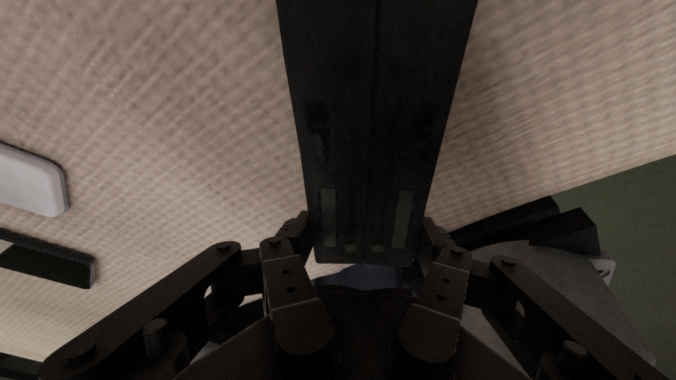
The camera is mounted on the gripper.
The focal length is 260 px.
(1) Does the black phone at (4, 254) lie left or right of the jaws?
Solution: left
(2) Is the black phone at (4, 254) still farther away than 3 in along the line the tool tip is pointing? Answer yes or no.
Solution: yes
